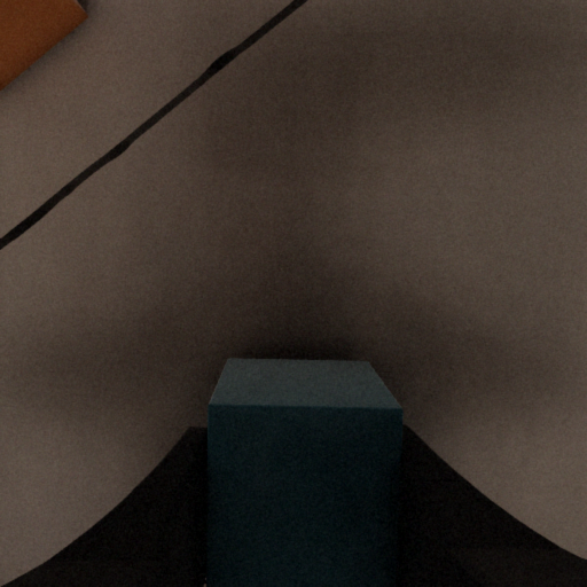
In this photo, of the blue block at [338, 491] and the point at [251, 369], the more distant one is the point at [251, 369].
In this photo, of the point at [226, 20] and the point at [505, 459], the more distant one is the point at [505, 459].
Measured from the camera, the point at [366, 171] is 138 mm away.
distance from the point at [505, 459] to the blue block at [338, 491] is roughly 78 mm
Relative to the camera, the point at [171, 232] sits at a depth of 140 mm.
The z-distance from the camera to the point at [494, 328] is 145 mm.
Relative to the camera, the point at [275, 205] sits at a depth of 139 mm.
